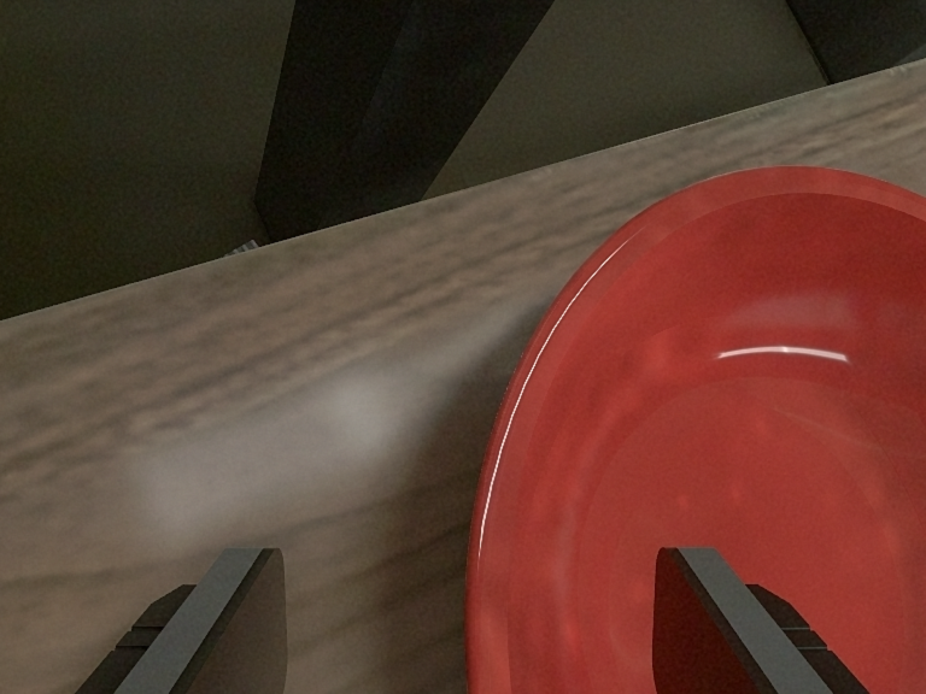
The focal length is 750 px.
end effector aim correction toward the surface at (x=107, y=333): 0.065 m left; 0.034 m up
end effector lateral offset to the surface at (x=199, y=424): 0.049 m left
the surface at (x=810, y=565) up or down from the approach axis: down
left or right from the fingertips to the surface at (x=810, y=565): right
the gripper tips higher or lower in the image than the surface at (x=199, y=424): lower
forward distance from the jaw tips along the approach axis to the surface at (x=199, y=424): 0.039 m
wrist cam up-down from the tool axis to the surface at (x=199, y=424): 0.017 m up
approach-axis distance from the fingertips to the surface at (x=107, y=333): 0.040 m
